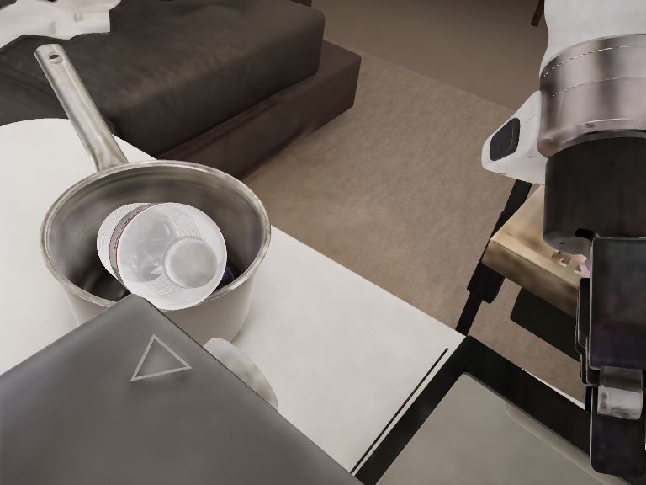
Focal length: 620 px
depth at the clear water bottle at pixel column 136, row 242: 345 millimetres
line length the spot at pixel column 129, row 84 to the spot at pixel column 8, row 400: 1208 millimetres
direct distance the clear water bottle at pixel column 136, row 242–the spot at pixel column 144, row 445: 183 millimetres
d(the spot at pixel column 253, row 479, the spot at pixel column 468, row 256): 1580 millimetres
